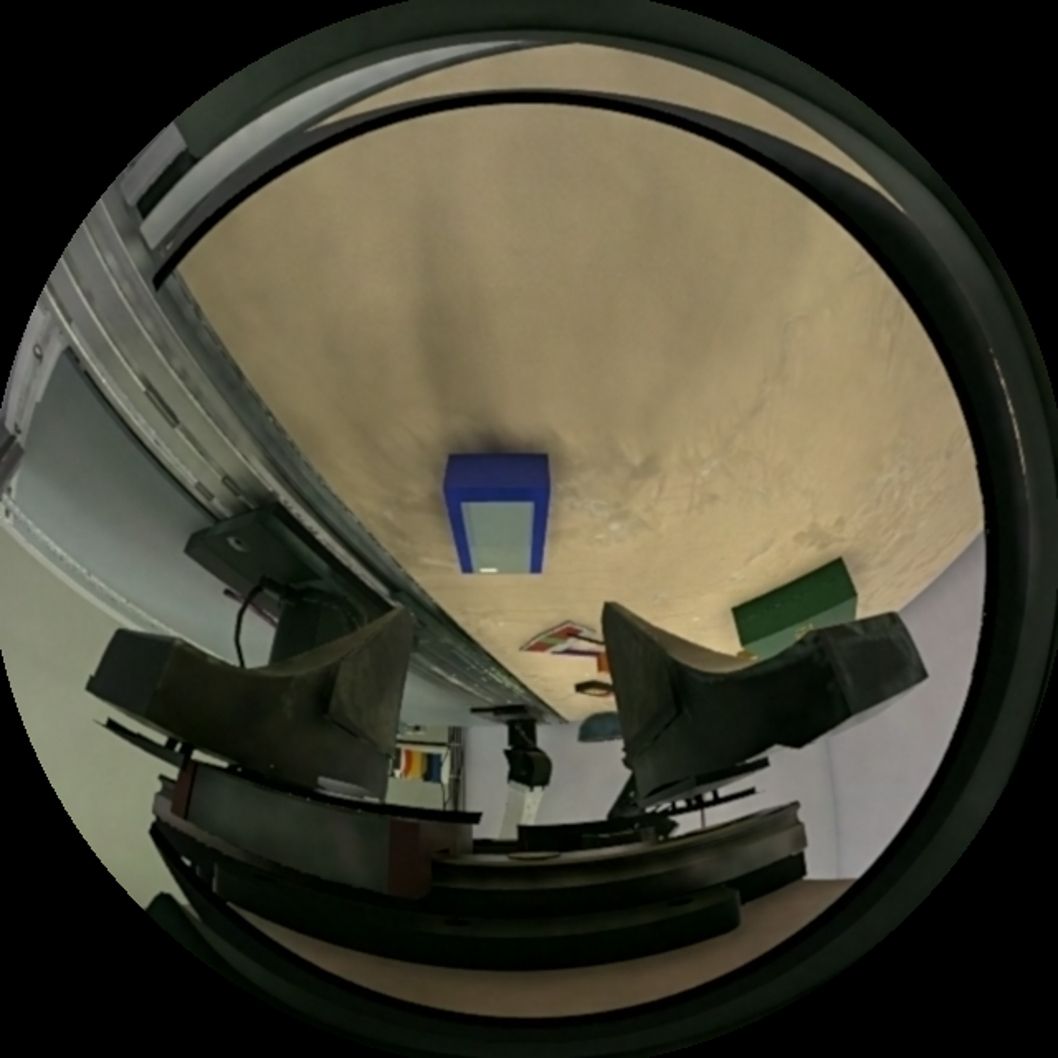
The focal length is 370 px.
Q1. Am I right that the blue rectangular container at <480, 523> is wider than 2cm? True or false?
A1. true

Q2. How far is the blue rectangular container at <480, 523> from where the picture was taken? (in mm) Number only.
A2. 174

